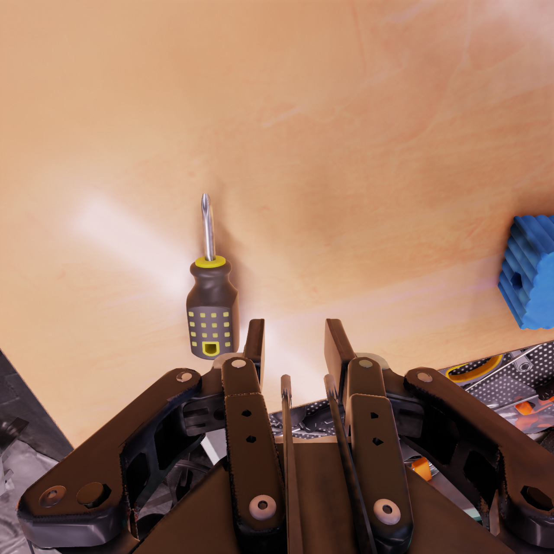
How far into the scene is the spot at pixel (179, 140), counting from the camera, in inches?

I'd estimate 7.5 in.

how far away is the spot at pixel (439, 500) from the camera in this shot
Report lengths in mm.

Roughly 80 mm from the viewpoint.

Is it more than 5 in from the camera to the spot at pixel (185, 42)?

Yes.

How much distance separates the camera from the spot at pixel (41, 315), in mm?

230 mm.

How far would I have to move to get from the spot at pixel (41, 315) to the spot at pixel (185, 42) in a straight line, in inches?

I get 7.4 in.

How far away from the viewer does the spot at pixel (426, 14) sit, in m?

0.167 m, roughly.

